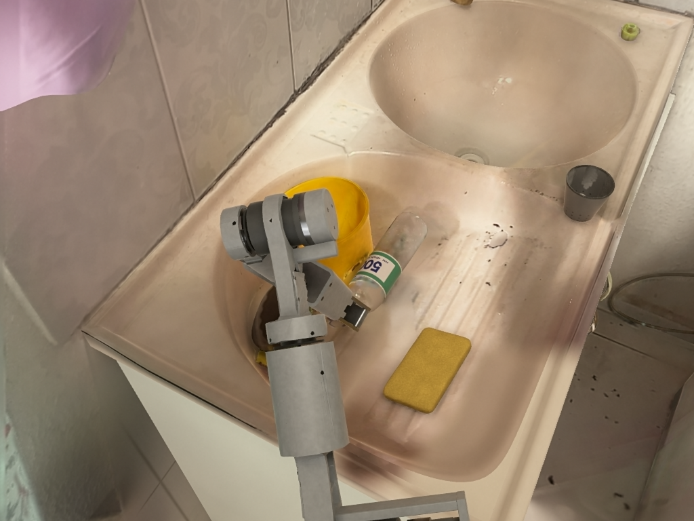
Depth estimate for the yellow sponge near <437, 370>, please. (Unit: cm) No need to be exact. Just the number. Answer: 83
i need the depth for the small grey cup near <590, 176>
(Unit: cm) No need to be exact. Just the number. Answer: 92
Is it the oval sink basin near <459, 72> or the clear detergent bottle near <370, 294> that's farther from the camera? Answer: oval sink basin
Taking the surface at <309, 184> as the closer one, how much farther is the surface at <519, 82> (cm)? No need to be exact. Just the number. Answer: 33
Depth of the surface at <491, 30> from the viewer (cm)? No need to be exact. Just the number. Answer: 130
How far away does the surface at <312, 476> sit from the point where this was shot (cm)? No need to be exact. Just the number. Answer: 52
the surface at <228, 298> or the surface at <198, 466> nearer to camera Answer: surface at <228, 298>
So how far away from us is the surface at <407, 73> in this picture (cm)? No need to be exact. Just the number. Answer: 128
